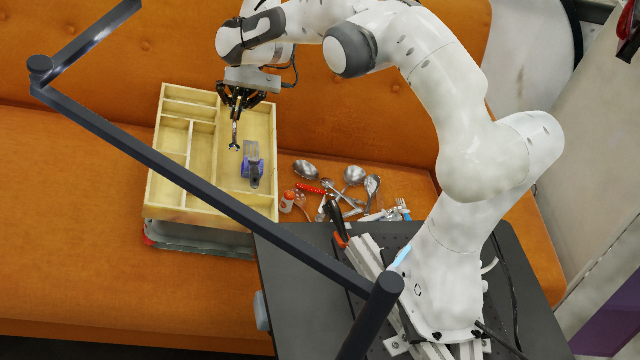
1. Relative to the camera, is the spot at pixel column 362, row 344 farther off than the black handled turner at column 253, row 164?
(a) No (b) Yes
(a) No
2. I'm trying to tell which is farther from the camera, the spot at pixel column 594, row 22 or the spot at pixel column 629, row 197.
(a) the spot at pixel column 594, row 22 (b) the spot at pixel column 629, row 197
(a) the spot at pixel column 594, row 22
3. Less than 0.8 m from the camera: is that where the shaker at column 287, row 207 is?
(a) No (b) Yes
(a) No
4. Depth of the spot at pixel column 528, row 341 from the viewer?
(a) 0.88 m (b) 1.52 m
(b) 1.52 m
